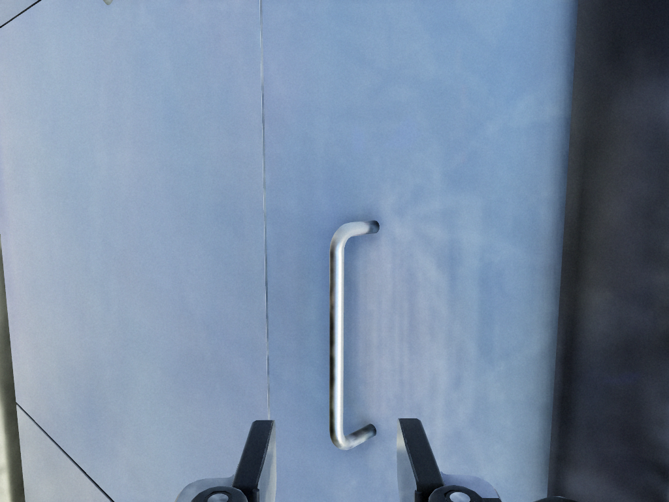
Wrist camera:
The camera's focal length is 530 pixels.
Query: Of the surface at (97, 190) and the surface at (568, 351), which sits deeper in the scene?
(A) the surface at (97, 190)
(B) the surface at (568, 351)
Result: A
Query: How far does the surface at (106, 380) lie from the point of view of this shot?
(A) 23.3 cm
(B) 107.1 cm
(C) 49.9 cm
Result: C
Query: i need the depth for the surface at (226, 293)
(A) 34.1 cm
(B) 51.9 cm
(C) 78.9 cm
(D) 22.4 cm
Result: A
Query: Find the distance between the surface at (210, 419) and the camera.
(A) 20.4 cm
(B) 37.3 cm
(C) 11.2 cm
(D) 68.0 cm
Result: B
